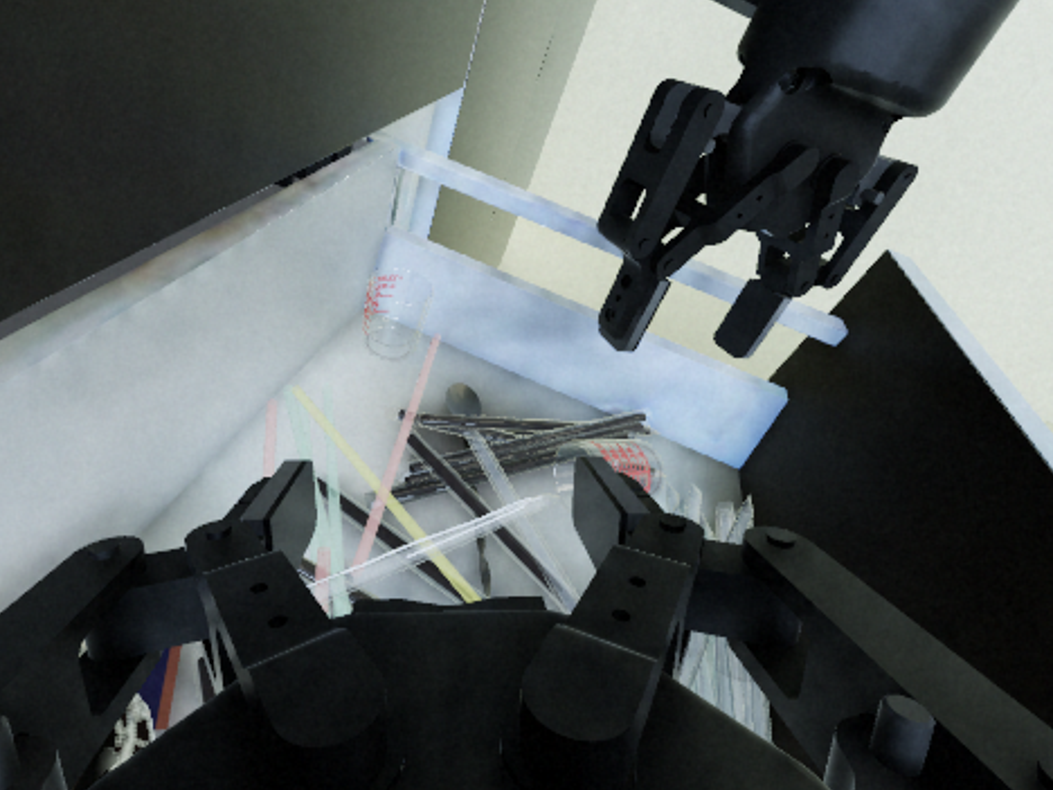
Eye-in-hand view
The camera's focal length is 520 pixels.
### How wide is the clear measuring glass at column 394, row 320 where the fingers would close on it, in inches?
Around 1.6 in, I'd say.

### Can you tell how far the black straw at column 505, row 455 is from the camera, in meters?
The black straw at column 505, row 455 sits about 0.316 m away.

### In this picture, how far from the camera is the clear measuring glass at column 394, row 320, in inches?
It's roughly 13.5 in from the lens.

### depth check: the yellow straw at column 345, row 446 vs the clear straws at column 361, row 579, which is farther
My answer is the yellow straw.

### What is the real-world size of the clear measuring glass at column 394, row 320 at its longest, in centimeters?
around 6.6 cm

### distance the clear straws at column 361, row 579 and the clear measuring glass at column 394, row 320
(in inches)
Roughly 7.1 in in a straight line.

